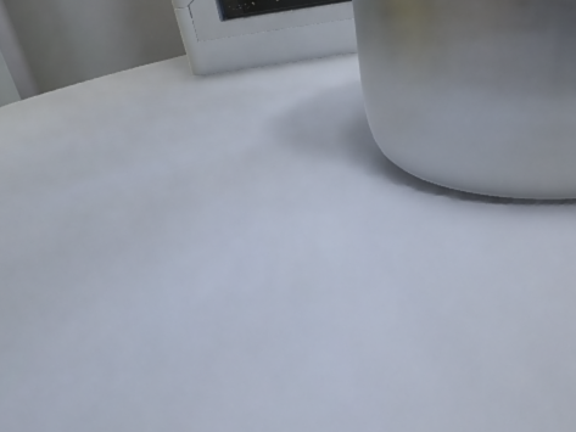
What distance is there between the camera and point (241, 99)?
12.92 inches

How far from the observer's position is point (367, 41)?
0.149 metres

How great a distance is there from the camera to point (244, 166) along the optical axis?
210 mm

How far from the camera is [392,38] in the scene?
13.3cm

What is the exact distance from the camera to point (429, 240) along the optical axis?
0.422 ft

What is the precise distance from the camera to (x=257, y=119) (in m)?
0.273

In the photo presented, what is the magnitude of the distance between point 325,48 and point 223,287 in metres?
0.339

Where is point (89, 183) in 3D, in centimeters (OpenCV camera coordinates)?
(-8.9, -1.8, 23.0)

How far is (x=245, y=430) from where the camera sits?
92 mm

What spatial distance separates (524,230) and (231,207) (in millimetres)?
102

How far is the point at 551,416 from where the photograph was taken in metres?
0.077

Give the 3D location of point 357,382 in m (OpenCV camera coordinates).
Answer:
(0.015, 0.032, 0.094)
